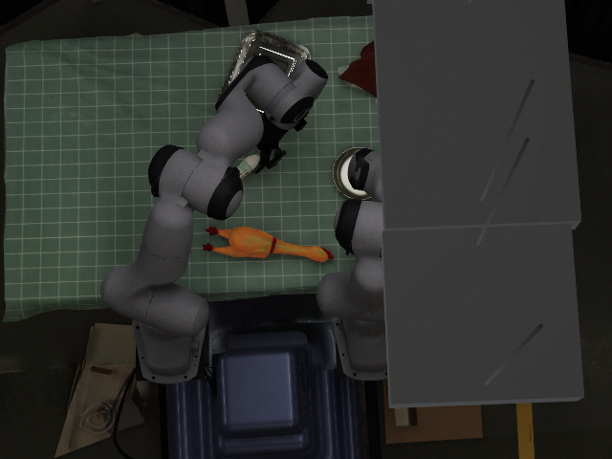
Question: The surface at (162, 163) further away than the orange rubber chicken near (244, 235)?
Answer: Nope

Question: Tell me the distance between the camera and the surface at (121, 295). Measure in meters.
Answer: Measured from the camera, the surface at (121, 295) is 3.37 m away.

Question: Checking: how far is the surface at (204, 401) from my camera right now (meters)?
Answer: The surface at (204, 401) lies at roughly 4.08 m from the camera.

